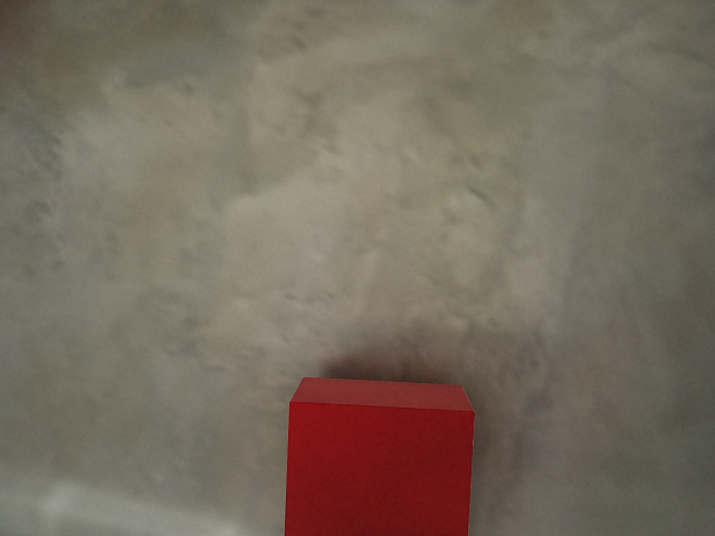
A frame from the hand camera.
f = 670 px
camera range to the surface at [263, 332] = 13.9 cm
depth reading for the surface at [610, 419] = 13.7 cm
depth of the surface at [649, 254] = 13.4 cm
the surface at [94, 474] range from camera = 14.2 cm
the surface at [41, 75] / the surface at [610, 419] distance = 13.7 cm
viewer distance to the surface at [41, 75] = 13.8 cm
